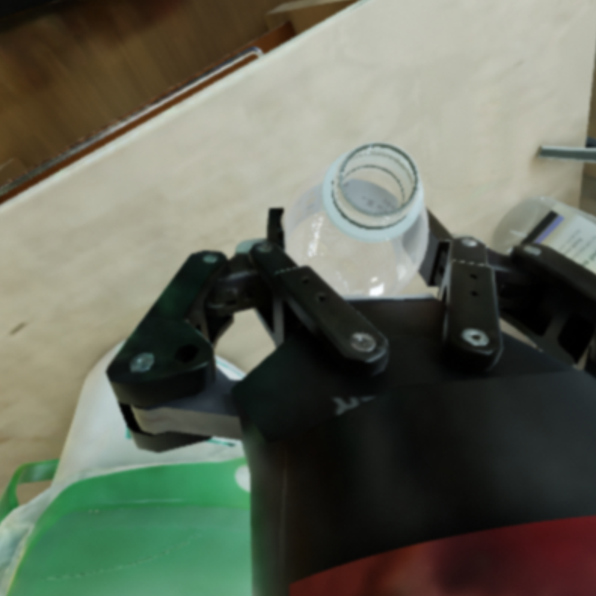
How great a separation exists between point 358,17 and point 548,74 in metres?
0.227

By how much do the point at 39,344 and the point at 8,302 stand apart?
6.1 cm

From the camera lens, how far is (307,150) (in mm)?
350

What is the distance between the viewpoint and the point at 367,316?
3.98 inches

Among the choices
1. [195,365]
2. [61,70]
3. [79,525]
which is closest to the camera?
[195,365]

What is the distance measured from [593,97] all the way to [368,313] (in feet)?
3.336

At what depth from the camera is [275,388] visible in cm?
8.0

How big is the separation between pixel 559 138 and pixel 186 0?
3.214 ft

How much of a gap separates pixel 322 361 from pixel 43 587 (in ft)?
1.000

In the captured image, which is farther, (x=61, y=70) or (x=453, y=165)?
(x=61, y=70)

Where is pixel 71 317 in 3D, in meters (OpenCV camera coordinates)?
(-0.244, 0.020, 0.384)

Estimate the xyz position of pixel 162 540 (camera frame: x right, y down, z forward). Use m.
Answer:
(-0.099, 0.175, 0.269)

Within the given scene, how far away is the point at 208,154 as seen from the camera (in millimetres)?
326

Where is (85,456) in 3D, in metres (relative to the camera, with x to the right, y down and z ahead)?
(-0.165, 0.121, 0.282)

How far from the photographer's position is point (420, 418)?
4.6cm

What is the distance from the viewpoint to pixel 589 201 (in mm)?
928

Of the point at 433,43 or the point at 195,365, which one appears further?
the point at 433,43

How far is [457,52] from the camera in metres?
0.336

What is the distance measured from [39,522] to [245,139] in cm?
32.9

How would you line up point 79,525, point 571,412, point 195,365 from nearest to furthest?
point 571,412, point 195,365, point 79,525

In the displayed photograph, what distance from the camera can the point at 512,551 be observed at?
3.0 centimetres

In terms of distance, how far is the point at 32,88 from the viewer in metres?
0.924

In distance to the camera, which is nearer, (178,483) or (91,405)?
(178,483)
